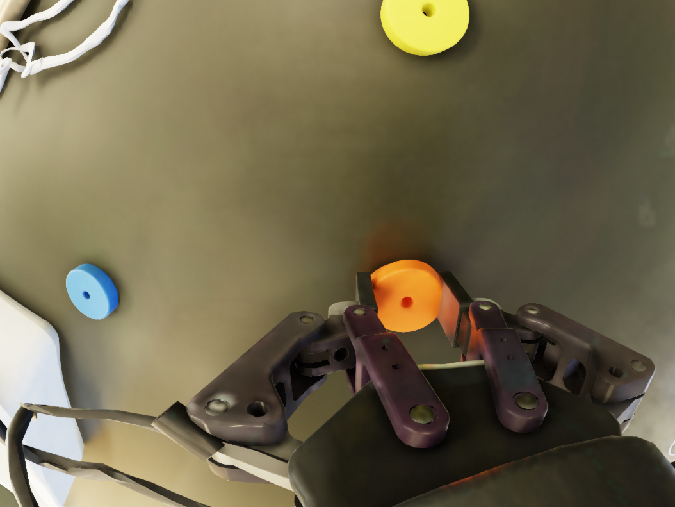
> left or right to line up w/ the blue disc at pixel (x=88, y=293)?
To line up with the blue disc at pixel (x=88, y=293), the gripper must shift left.
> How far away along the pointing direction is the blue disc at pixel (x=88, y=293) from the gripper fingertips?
The blue disc at pixel (x=88, y=293) lies ahead of the gripper tips, along the gripper axis, by 0.7 centimetres.
